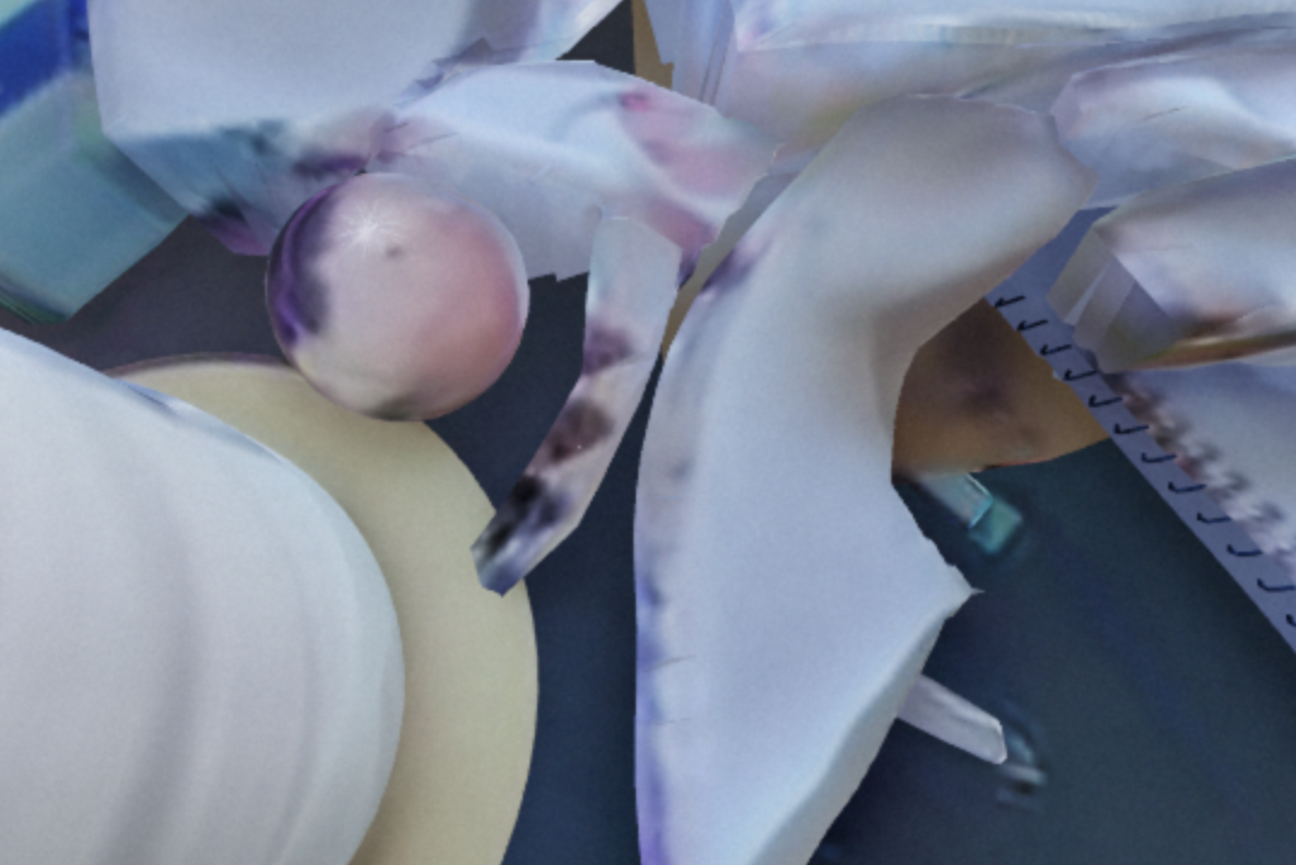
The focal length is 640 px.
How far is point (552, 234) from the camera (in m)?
0.12
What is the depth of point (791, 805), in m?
0.08
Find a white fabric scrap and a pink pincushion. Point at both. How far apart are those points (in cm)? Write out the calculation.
White fabric scrap: at (726, 550), depth ≈ 9.1 cm
Pink pincushion: at (343, 271), depth ≈ 10.2 cm
Difference in the image plane ≈ 7.4 cm
Depth difference = 10.2 − 9.1 = 1.1 cm
Total distance = √(difference in the image plane² + depth difference²) = √(7.4² + 1.1²) = 7.5 cm
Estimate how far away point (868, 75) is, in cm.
9.6
